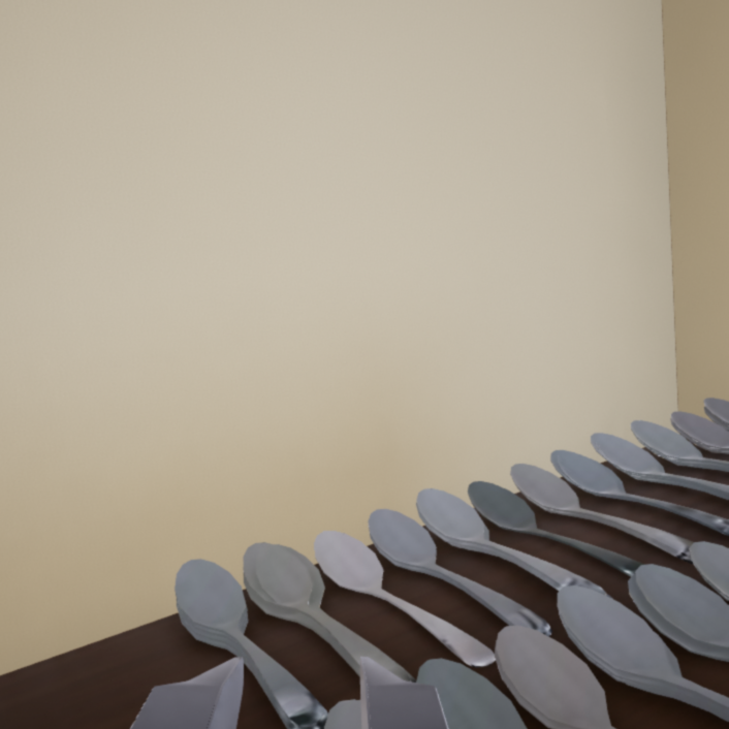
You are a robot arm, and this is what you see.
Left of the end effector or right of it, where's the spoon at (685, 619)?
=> right
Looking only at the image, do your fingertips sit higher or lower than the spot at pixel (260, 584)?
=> lower
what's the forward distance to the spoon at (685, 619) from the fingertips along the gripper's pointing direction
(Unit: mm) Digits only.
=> 280
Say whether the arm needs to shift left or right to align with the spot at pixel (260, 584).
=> left
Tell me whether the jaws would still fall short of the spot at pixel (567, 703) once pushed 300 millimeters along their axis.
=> no
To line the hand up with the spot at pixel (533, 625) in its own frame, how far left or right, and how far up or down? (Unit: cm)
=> right: 12.6, down: 9.5
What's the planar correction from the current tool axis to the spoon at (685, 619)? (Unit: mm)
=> right: 207, down: 84
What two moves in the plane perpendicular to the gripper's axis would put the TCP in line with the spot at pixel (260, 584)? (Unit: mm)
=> left: 43, down: 93
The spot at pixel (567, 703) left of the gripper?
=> no
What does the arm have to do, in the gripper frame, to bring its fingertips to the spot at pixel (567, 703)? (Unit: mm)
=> right: 124, down: 107, forward: 221
